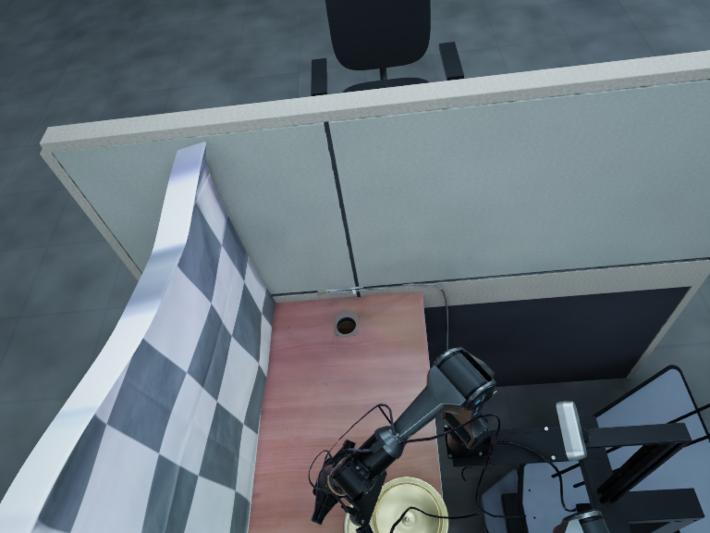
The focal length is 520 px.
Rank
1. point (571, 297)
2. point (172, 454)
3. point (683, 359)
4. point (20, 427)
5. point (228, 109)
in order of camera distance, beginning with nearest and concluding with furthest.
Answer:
point (172, 454)
point (228, 109)
point (571, 297)
point (683, 359)
point (20, 427)

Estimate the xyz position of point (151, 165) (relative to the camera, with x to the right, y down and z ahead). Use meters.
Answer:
(-0.437, -0.217, 1.114)

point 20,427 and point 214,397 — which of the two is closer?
point 214,397

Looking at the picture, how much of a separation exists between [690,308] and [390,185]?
171.0 cm

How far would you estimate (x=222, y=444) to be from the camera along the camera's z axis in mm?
1147

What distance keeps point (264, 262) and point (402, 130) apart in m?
0.547

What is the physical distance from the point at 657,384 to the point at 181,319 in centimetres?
154.1

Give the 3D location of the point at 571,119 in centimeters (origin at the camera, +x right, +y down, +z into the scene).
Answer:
(43.4, -29.3, 104.1)

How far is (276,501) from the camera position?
121.6 centimetres

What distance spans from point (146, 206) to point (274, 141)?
373 mm

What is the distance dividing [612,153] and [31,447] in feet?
7.805

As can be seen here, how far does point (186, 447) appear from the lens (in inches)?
39.73

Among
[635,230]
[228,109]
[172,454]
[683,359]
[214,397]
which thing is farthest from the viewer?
[683,359]

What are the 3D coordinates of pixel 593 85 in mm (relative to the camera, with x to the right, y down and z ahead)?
(448, -340, 978)

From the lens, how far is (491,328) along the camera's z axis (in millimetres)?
1710

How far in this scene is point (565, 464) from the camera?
1605 millimetres

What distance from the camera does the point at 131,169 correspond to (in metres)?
1.123

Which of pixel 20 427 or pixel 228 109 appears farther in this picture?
pixel 20 427

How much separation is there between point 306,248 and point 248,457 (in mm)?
533

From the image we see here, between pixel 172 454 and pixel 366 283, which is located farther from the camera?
pixel 366 283

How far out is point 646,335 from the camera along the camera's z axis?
177.0 centimetres

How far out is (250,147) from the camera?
108.0 centimetres

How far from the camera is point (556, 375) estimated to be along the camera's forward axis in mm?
2008
